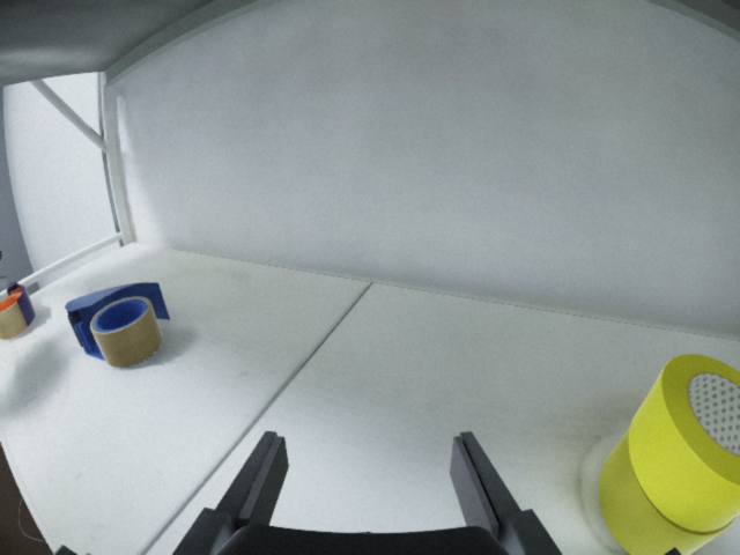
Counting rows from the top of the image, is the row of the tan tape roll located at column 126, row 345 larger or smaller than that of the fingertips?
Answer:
Smaller
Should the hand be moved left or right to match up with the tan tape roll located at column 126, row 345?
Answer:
Left
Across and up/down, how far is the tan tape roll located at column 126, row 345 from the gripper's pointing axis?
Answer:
26.2 centimetres left, then 3.3 centimetres down
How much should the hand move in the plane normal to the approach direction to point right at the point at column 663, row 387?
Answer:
17.9 centimetres right, then 1.1 centimetres down
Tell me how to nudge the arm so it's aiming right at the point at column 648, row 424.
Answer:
17.1 centimetres right, then 3.4 centimetres down
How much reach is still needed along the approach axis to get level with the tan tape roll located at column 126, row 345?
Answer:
About 17.1 centimetres
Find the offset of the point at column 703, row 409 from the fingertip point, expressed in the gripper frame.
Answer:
25.4 centimetres right, then 4.4 centimetres down, then 3.0 centimetres forward
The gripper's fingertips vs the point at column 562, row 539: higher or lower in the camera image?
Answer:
Higher
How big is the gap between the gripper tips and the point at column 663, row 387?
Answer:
About 18.2 centimetres
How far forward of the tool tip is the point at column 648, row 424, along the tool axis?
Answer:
About 2.8 centimetres
